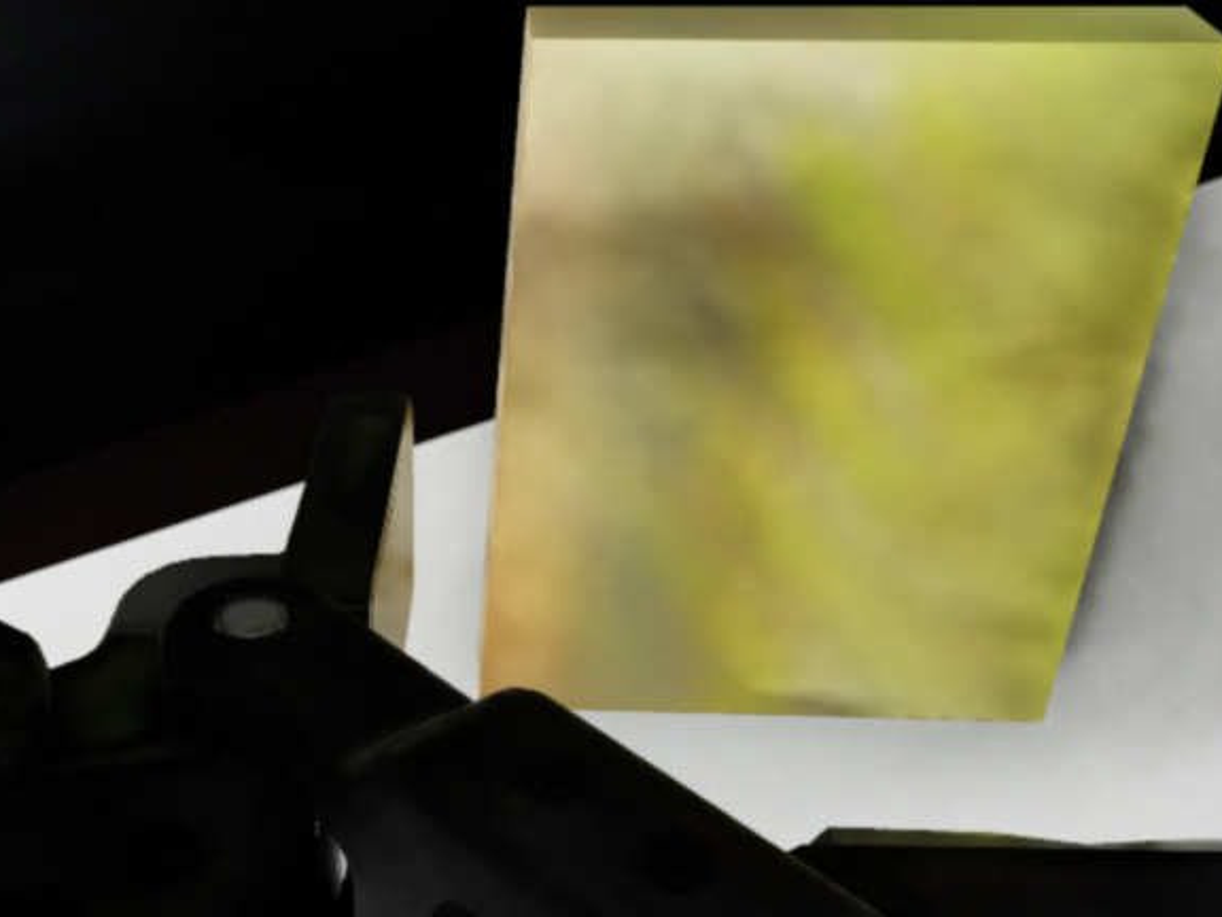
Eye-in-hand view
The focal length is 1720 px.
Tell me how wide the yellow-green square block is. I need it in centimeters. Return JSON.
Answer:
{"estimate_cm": 7.5}
